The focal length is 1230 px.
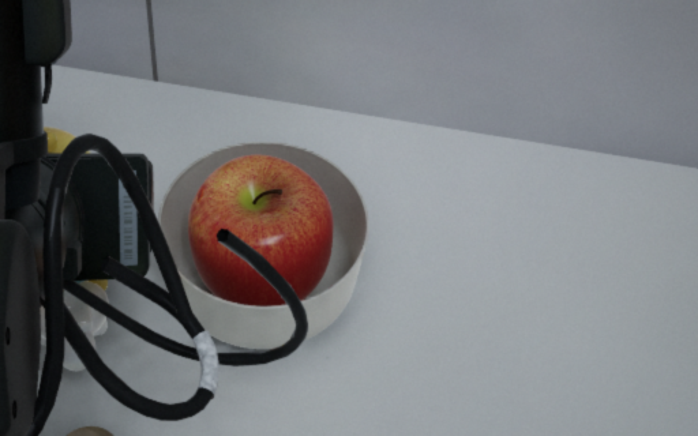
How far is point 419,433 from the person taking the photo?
0.637m

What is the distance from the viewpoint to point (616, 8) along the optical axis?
0.675 m

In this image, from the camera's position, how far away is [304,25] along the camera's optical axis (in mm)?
722

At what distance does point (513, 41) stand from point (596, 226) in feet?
0.398

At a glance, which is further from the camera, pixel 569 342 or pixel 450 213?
pixel 450 213

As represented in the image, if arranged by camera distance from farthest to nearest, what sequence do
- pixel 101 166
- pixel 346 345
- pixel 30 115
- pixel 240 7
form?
1. pixel 240 7
2. pixel 346 345
3. pixel 101 166
4. pixel 30 115

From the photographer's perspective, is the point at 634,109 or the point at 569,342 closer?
the point at 569,342

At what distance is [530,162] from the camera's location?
757mm

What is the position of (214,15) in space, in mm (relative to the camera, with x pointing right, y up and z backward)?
(-80, 120, -728)

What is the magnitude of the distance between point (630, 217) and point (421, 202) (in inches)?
4.95

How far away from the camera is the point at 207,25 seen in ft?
2.410

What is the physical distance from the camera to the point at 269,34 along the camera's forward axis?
73.3cm

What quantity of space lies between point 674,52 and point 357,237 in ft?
0.685

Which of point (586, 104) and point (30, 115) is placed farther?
point (586, 104)

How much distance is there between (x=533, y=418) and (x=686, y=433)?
0.081 metres

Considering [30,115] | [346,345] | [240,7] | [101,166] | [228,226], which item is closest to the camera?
[30,115]

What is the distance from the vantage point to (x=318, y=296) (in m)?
0.616

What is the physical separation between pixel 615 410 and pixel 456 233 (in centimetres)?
13.9

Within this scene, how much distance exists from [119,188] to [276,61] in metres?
0.281

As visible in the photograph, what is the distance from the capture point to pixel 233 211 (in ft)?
2.058

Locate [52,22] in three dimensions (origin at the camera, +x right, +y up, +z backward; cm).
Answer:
(-9.1, 6.0, -37.8)

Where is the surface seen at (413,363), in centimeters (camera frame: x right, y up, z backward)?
(3.5, -7.9, -66.3)

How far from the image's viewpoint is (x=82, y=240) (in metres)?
0.485
